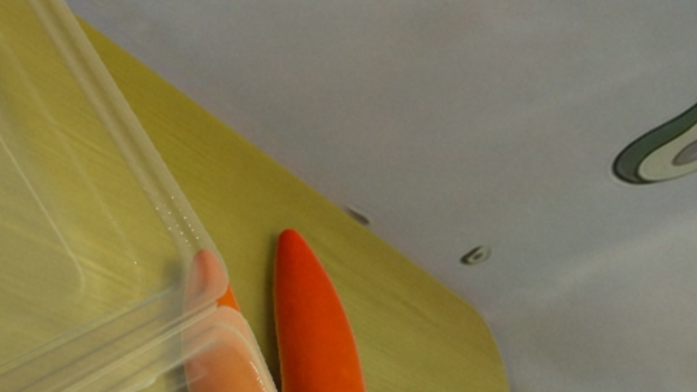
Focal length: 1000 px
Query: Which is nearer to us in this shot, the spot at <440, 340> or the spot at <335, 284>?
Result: The spot at <335, 284>.
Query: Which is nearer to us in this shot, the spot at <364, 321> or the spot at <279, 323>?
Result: The spot at <279, 323>.
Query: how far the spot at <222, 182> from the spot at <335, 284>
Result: Approx. 9.1 cm.
